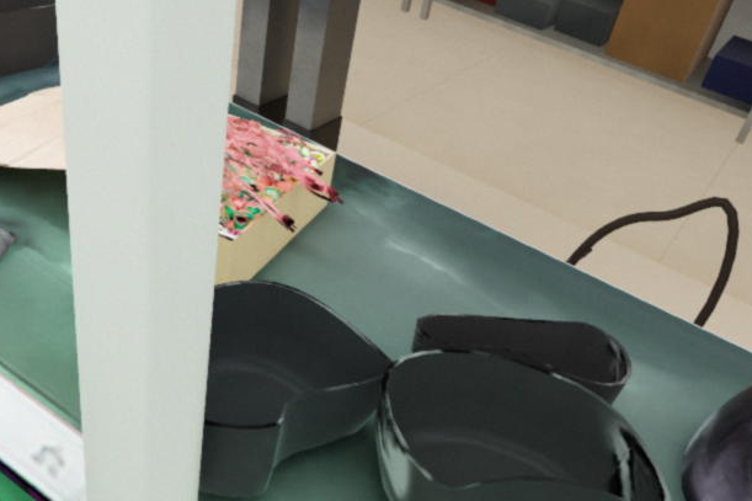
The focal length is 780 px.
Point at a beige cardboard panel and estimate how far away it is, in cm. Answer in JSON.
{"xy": [41, 132], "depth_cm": 65.0}
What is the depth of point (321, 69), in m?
1.054
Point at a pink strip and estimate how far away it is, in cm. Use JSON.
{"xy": [316, 186], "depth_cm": 58.1}
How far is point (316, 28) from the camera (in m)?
1.023
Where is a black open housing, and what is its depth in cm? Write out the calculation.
Location: (520, 480)
Opposite edges: (376, 443), (658, 466)
Apparent size = sqrt((658 - 376)^2 + (466 - 443)^2) = 283 px
Actual size ≈ 15.1 cm
Depth = focal length * actual size / apparent size = 780 * 15.1 / 283 = 41.6 cm
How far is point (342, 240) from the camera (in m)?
0.647
